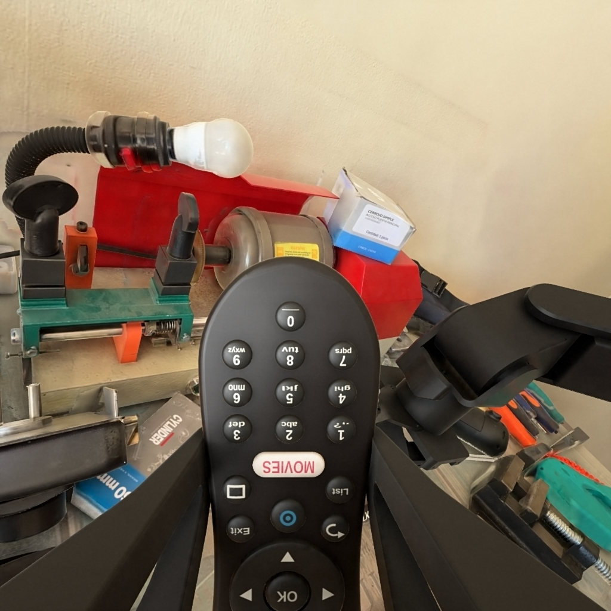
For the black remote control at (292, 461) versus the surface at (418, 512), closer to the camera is the surface at (418, 512).
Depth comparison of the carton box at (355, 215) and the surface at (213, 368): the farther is the carton box at (355, 215).
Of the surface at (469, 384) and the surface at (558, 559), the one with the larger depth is the surface at (558, 559).
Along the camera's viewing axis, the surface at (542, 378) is 341 mm out.
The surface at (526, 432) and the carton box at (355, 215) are 453 mm apart.
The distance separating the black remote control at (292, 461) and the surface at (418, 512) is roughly 37 mm.
